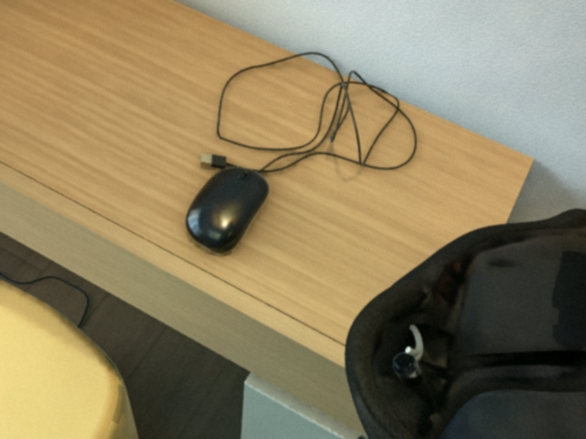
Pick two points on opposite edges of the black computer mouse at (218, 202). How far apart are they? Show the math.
Physical size ≈ 6.7 cm
Opposite edges: (199, 190), (251, 223)
Apparent size = √((251 − 199)² + (223 − 190)²) = 62 px
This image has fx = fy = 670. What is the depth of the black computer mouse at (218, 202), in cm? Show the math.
Depth = focal length × physical size ÷ apparent size = 670 × 6.7 ÷ 62 = 72.4 cm
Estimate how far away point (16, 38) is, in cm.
85.5
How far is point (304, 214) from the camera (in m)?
0.738
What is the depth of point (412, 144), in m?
0.810
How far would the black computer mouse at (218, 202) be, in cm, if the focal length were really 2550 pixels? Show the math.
Depth = focal length × physical size ÷ apparent size = 2550 × 6.7 ÷ 62 = 275.6 cm
